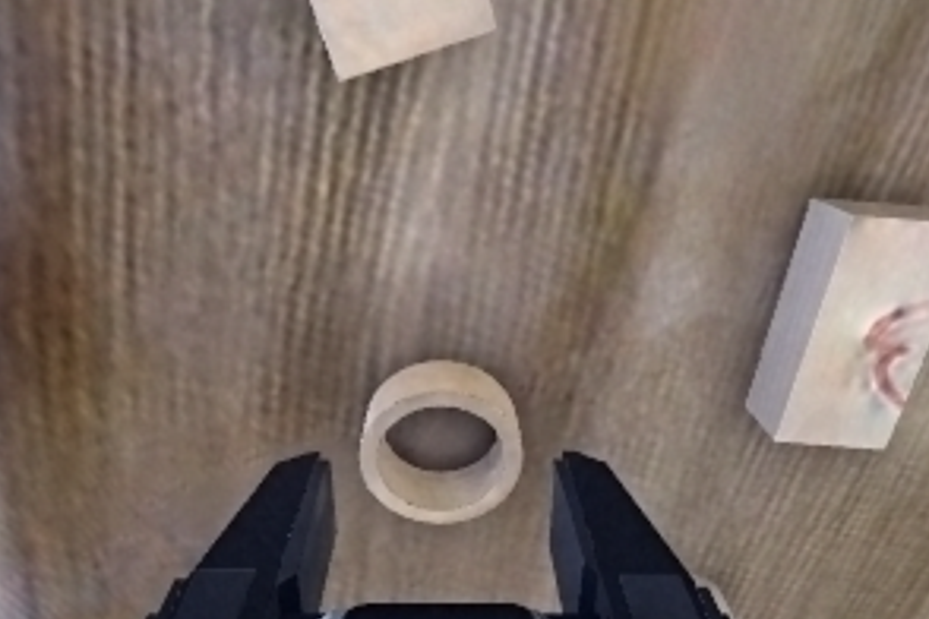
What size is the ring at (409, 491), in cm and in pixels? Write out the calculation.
Actual size ≈ 4.4 cm
Opposite edges: (440, 360), (440, 524)
Apparent size = 524 - 360 = 164 px
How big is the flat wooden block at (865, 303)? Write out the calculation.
Actual size ≈ 6.1 cm
Opposite edges: (821, 445), (897, 205)
Apparent size = sqrt((897 - 821)^2 + (445 - 205)^2) = 252 px
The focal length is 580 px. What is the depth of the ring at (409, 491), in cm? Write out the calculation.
Distance from the camera = focal length * actual size / apparent size = 580 * 4.4 / 164 = 15.6 cm
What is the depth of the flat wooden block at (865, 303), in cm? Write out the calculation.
Distance from the camera = focal length * actual size / apparent size = 580 * 6.1 / 252 = 14.0 cm
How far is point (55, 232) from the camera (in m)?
0.14
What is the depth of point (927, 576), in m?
0.18
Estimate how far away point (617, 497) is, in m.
0.12
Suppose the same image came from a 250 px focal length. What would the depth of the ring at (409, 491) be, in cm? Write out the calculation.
Distance from the camera = focal length * actual size / apparent size = 250 * 4.4 / 164 = 6.7 cm
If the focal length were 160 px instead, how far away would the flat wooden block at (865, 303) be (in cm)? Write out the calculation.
Distance from the camera = focal length * actual size / apparent size = 160 * 6.1 / 252 = 3.9 cm
